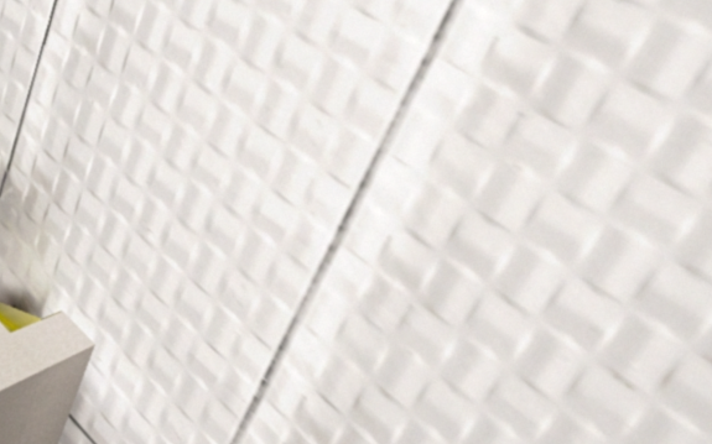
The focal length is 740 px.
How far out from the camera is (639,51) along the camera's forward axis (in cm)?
41.5

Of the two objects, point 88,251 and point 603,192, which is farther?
point 88,251

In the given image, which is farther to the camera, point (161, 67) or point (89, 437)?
point (89, 437)

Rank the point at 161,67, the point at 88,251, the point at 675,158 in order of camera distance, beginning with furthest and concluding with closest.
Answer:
the point at 88,251 > the point at 161,67 > the point at 675,158

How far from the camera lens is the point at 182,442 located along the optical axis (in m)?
0.65

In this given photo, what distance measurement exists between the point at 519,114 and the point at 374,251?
0.14 m

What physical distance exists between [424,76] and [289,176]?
0.423ft

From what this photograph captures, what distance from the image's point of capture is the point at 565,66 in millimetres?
435

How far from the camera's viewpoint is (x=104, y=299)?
66.7 cm

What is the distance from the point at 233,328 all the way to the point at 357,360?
4.46 inches

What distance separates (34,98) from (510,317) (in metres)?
0.48

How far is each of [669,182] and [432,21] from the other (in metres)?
0.17

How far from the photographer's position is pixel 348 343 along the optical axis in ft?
1.78

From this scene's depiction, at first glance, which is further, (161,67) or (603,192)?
(161,67)

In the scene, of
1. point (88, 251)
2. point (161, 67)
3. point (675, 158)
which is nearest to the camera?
point (675, 158)

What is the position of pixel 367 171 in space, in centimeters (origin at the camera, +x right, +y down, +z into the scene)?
(0.7, -3.5, 51.0)

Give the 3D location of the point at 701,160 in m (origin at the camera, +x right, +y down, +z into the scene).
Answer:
(0.181, -0.034, 0.412)

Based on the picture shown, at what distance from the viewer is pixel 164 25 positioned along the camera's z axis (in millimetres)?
578

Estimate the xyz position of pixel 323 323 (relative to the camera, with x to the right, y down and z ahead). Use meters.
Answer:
(-0.025, 0.074, 0.550)

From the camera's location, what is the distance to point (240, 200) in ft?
1.87

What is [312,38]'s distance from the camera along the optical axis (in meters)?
0.51

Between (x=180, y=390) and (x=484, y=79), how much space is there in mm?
373

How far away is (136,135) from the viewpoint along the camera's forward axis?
2.012 ft
